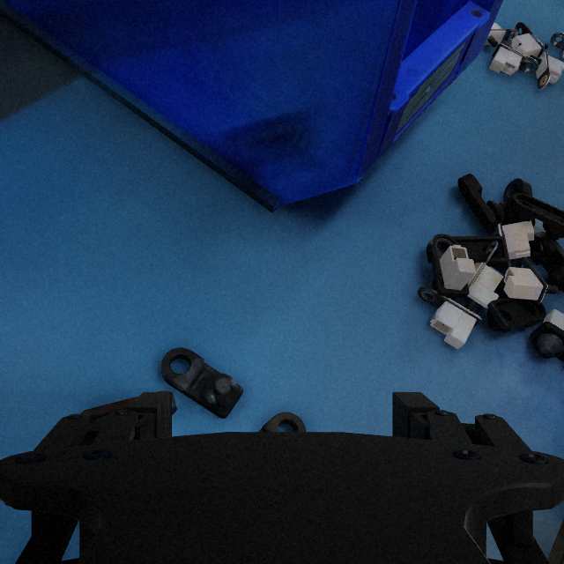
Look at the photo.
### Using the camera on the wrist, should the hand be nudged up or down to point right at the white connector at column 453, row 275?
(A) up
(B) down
(A) up

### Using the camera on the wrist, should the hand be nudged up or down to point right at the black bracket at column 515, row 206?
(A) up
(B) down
(A) up

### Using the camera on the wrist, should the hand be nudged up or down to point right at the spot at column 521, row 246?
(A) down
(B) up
(B) up

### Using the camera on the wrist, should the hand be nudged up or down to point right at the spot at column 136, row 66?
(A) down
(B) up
(B) up

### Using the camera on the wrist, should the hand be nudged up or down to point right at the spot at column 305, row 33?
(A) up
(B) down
(A) up

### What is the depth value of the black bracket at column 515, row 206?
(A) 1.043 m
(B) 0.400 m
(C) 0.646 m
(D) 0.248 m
(B) 0.400 m

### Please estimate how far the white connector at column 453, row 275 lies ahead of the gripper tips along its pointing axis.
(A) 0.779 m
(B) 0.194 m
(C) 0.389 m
(B) 0.194 m

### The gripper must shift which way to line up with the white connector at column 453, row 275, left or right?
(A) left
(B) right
(B) right

